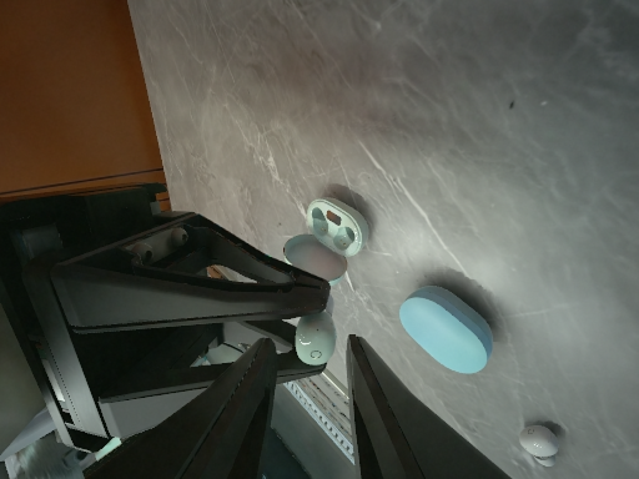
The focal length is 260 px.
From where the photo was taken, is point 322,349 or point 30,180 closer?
point 322,349

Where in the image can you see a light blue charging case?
(453, 328)

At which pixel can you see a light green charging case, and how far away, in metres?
[345, 236], 0.219 metres

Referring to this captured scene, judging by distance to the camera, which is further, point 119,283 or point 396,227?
point 396,227

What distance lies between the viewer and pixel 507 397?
0.181 meters

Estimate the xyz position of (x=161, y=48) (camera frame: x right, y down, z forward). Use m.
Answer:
(-0.213, -0.259, 0.352)

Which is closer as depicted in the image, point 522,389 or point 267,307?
point 267,307

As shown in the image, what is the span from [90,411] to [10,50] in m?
0.550

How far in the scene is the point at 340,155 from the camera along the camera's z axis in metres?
0.208

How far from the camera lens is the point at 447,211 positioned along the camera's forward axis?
16.6 centimetres

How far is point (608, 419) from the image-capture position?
0.145 meters

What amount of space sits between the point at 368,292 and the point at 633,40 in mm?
201

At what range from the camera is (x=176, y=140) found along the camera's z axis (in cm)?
42.5

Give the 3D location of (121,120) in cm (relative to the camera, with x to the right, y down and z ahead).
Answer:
(-37.1, -22.3, 48.7)

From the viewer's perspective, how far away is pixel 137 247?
0.091 metres

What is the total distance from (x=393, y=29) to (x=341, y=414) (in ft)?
1.376

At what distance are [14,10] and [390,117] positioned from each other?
1.779 feet

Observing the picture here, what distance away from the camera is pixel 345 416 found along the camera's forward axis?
0.362 metres

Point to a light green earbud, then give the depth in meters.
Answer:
[322, 331], 0.089 meters

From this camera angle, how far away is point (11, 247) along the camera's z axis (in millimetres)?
82
